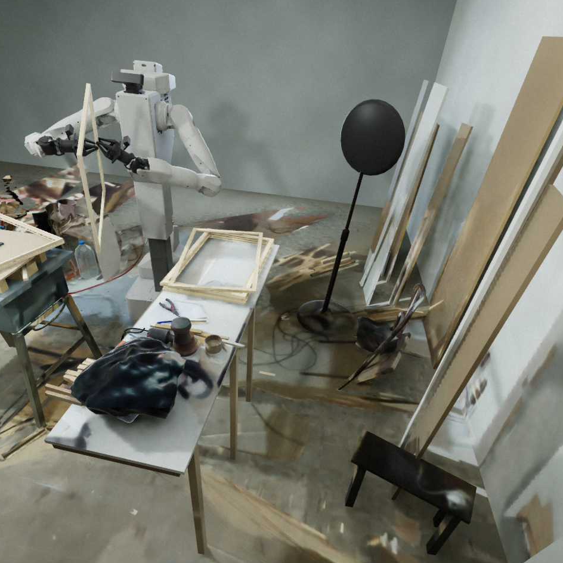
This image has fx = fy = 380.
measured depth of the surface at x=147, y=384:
1.2 m
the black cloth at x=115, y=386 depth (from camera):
1.2 m
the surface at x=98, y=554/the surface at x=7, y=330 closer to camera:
The surface at x=98, y=554
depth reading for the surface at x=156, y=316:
1.7 m
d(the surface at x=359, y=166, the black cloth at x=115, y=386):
2.0 m
